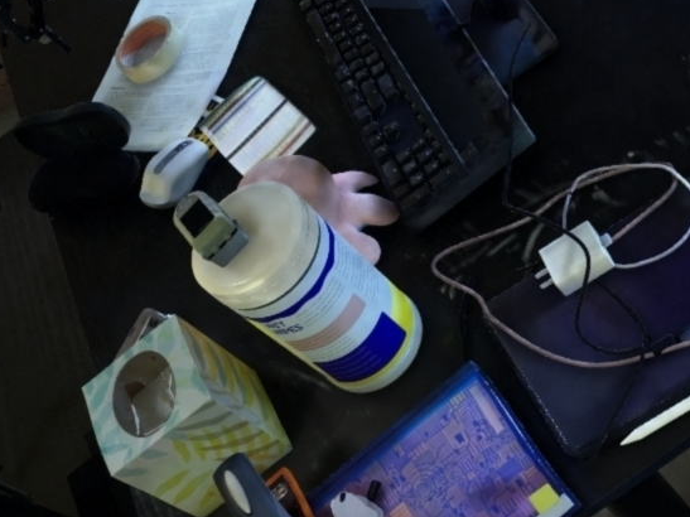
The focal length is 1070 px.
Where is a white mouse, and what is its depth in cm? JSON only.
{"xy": [169, 175], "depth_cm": 123.4}
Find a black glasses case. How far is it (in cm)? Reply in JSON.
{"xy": [72, 154], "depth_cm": 131.9}
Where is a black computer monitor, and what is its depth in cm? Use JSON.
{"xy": [428, 64], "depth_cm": 87.9}
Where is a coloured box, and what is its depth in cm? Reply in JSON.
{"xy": [196, 430], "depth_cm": 93.7}
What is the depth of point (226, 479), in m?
0.865
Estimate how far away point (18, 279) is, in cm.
254.4
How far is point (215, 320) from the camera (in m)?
1.144
